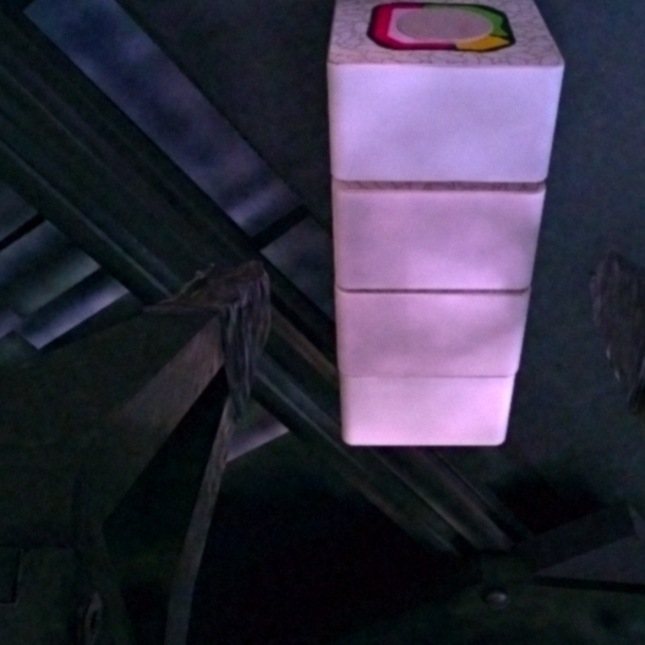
end effector to the spot at pixel (x=322, y=610) axial = 3.5 cm
the spot at pixel (x=280, y=410) left-right relation to gripper = left
the spot at pixel (x=322, y=610) left-right relation to gripper = left
left or right from the fingertips to the spot at pixel (x=69, y=295) = left
the spot at pixel (x=69, y=295) forward distance from tips along the gripper's pointing direction = 3.4 cm
